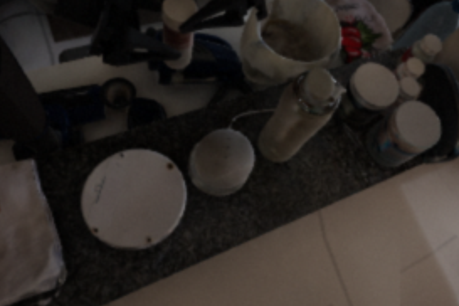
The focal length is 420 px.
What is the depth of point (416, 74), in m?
0.832
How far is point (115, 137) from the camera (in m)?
0.734
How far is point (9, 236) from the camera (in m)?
0.620
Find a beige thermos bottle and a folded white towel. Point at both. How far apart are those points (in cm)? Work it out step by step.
Beige thermos bottle: pixel (286, 133), depth ≈ 64.8 cm
Folded white towel: pixel (9, 212), depth ≈ 62.9 cm
Difference in the image plane ≈ 43.1 cm
Depth difference = 64.8 − 62.9 = 1.9 cm
Straight-line distance = √(difference in the image plane² + depth difference²) = √(43.1² + 1.9²) = 43.1 cm
